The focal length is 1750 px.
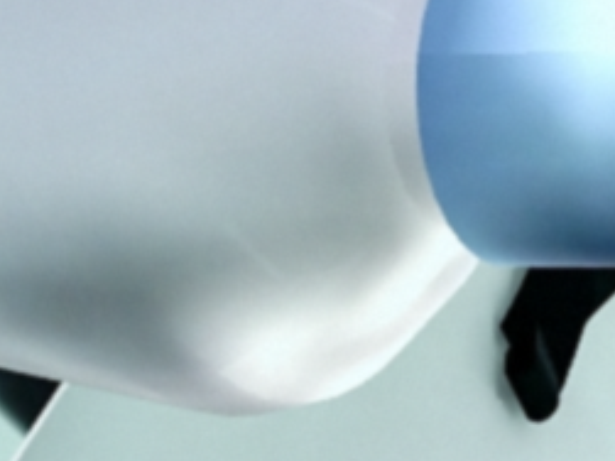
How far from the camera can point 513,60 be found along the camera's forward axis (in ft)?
0.473

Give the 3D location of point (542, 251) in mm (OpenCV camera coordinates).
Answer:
(21, 2, 153)

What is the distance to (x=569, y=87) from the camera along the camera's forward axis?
14.1cm

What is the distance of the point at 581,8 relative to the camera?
14.2cm

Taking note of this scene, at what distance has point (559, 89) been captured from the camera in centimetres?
14.2

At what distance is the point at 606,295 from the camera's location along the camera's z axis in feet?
1.620

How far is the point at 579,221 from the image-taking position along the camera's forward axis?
14.7 centimetres

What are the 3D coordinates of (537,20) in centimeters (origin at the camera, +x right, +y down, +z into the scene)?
(1.9, -1.7, 14.4)

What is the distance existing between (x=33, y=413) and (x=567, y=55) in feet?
0.565

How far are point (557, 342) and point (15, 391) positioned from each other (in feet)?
0.701

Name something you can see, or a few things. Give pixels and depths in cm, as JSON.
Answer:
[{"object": "water bottle", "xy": [150, 67], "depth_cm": 15.1}]

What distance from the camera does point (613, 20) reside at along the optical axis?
0.141 metres

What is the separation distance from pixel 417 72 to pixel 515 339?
0.311 m

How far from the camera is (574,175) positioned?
14.3 cm
